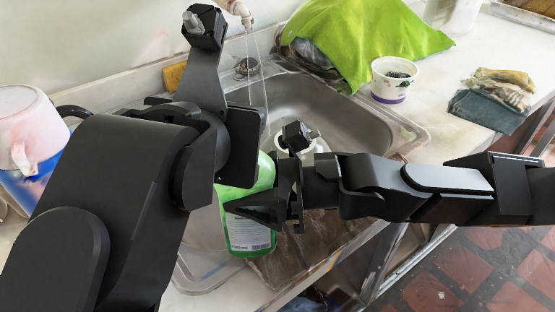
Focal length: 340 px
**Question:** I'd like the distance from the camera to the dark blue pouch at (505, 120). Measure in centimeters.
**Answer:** 82.2

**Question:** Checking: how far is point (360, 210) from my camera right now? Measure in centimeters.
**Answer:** 41.8

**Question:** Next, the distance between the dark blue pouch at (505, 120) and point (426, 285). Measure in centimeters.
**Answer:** 98.9

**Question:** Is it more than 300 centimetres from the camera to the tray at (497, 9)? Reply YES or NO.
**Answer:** NO.

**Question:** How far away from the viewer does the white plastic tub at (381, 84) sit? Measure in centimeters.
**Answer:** 84.4

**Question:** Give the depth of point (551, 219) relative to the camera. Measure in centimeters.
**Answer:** 50.0

